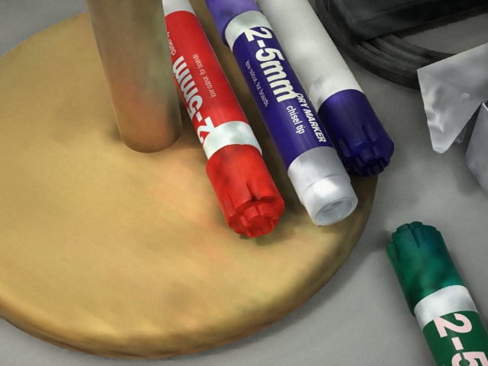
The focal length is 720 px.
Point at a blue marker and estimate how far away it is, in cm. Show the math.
Pixel: (304, 169)
Opposite edges: (267, 128), (312, 106)
Apparent size = sqrt((312 - 267)^2 + (128 - 106)^2) = 50 px
Physical size ≈ 1.8 cm
Depth = focal length * physical size / apparent size = 720 * 1.8 / 50 = 25.9 cm
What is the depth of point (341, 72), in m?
0.262
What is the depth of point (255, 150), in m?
0.244
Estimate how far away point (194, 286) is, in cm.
23.1
